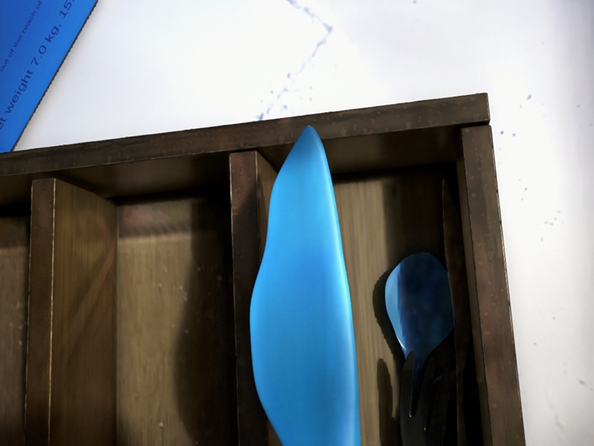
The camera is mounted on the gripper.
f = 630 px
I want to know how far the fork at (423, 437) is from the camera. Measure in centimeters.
19.7
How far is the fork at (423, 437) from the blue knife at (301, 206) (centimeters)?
9.1
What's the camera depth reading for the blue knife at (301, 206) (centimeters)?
15.6
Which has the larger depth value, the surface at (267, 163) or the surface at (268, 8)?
surface at (268, 8)
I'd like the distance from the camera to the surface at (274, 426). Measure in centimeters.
14.9
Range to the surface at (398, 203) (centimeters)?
22.3
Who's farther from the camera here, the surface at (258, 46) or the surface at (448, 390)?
surface at (258, 46)
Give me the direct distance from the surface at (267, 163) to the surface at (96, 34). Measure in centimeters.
11.9
